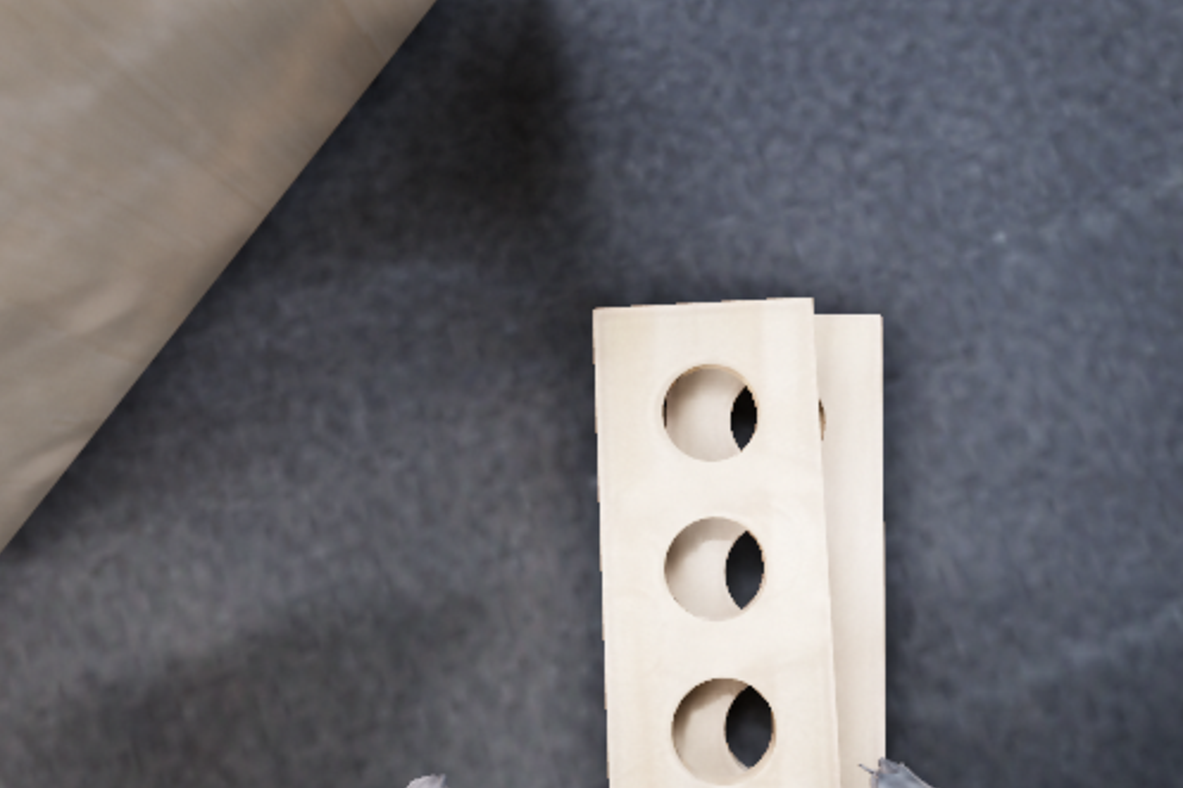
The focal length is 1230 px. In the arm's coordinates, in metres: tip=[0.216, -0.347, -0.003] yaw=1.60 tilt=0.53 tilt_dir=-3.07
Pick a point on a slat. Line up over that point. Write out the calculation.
Slat: at (646, 365)
Going straight down, the gripper lands at: (657, 758)
Error right in the picture ≈ -0.001 m
Error up in the picture ≈ 0.049 m
Picture right, in the arm's axes = (cos(yaw), sin(yaw)) = (cos(1.60), sin(1.60)) = (-0.029, 1.000)
Picture up, in the arm's axes = (-sin(yaw), cos(yaw)) = (-1.000, -0.029)
Move = error right * picture right + error up * picture up = -0.001 * (-0.029, 1.000) + 0.049 * (-1.000, -0.029) = (-0.049, -0.002) m
New position = tip + move = (0.216, -0.347) + (-0.049, -0.002) = (0.167, -0.349) m
Length of the move = sqrt((-0.049)^2 + (-0.002)^2) = 0.049 m
Already lined up (within 0.02 m)? 0.049 >= 0.02, so no
